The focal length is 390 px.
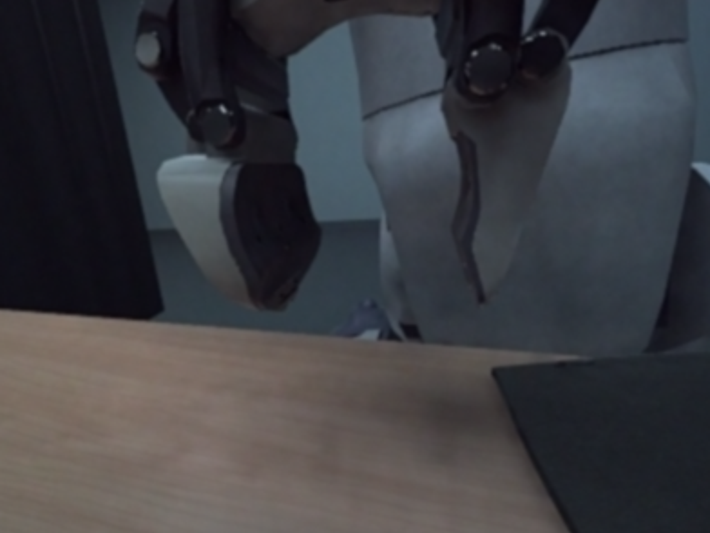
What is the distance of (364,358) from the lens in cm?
19.7

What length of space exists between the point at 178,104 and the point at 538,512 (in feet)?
0.477

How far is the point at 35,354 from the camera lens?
8.17 inches

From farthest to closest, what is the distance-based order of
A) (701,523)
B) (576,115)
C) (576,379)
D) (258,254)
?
1. (576,115)
2. (576,379)
3. (701,523)
4. (258,254)

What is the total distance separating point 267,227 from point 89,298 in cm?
160.6

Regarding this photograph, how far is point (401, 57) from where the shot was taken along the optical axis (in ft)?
0.901

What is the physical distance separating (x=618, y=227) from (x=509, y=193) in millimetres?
204

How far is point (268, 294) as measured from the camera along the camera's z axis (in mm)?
85

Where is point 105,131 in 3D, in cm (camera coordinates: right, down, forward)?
(-102.9, -55.2, 139.6)

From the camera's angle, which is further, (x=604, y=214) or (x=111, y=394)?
(x=604, y=214)

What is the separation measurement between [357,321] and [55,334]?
625 millimetres

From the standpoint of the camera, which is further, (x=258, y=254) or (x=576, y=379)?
(x=576, y=379)

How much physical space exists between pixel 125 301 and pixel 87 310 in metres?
0.190

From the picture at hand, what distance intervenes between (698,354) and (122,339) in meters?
0.285

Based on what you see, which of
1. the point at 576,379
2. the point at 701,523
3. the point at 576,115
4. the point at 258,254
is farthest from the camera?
the point at 576,115

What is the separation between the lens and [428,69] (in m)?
0.265

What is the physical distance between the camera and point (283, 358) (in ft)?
0.651

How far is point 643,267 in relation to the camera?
0.861 ft

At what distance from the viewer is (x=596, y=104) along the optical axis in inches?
9.53

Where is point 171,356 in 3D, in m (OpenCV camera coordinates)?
(-0.106, 0.051, 0.202)

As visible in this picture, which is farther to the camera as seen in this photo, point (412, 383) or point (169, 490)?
point (412, 383)

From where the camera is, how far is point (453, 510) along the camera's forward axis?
4.63 inches

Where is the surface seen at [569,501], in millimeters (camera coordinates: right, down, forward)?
(53, 61, 116)
